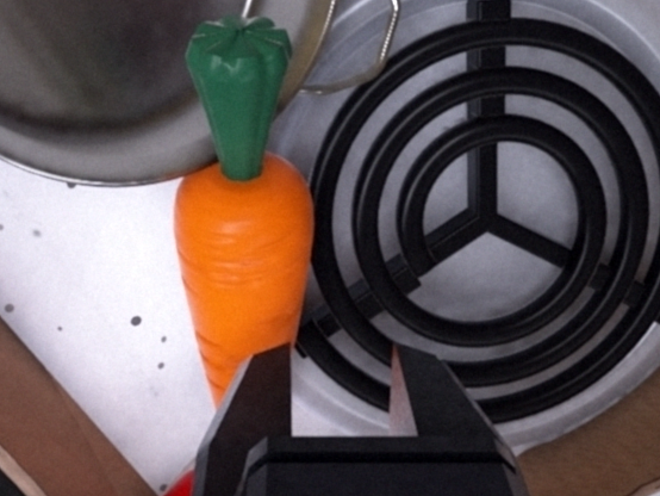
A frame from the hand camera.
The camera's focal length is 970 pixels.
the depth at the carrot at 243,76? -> 16.9 centimeters
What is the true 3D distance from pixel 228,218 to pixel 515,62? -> 8.8 centimeters
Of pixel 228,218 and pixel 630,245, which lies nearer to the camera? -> pixel 228,218
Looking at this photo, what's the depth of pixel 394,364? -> 17.1 centimeters
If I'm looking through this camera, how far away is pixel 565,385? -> 24.9 centimeters
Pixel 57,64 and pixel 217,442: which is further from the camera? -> pixel 57,64
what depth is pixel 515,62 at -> 23.3 centimeters
